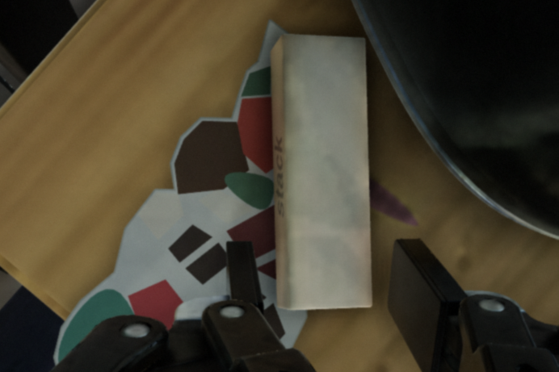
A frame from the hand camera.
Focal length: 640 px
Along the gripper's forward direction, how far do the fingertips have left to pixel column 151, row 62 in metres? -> 0.042
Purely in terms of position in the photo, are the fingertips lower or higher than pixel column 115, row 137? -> lower
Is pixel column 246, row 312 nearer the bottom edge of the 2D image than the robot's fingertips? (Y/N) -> Y
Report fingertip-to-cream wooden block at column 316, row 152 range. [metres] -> 0.033
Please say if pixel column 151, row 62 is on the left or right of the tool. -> left
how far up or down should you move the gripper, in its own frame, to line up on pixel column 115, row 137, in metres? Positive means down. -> -0.030
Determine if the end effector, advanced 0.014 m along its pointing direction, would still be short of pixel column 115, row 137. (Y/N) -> Y
